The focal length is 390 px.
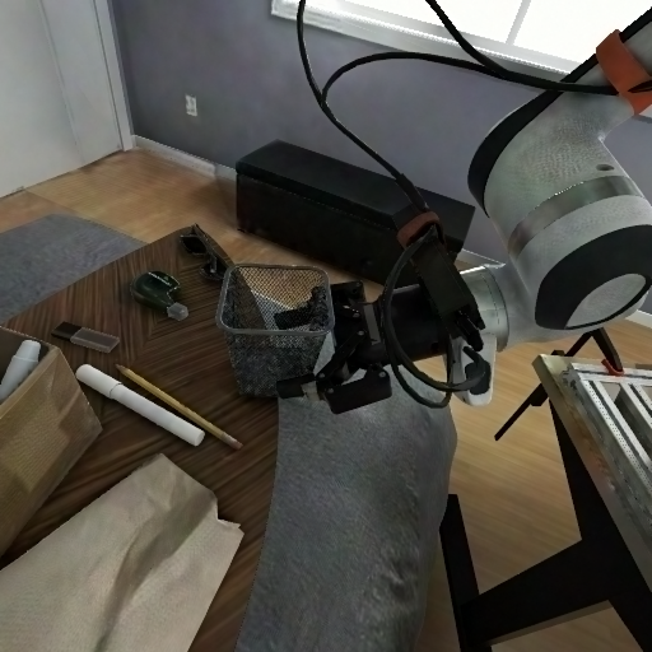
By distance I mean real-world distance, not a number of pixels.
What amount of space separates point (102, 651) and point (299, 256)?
2.02m

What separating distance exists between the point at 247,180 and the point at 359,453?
1.61 m

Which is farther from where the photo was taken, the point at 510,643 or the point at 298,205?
the point at 298,205

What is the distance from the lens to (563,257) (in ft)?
0.88

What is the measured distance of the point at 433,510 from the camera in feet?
3.12

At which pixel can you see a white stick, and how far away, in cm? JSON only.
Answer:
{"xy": [84, 373], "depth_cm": 37.5}

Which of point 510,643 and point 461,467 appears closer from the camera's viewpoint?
point 510,643

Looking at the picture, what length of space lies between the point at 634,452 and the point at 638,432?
68mm

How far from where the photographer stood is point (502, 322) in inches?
13.54

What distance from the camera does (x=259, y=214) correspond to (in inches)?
83.32

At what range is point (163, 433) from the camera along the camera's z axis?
0.36m

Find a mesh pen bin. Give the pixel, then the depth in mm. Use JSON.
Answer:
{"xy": [231, 311], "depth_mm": 369}

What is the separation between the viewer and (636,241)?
0.822ft

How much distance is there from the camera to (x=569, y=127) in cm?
29.4

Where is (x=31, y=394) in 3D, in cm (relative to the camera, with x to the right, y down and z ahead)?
(-19.8, 4.6, 26.0)

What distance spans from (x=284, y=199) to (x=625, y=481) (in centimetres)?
180.4

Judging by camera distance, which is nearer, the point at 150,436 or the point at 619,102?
the point at 619,102

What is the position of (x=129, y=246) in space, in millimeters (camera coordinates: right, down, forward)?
(-666, -270, 1312)

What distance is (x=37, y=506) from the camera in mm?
297
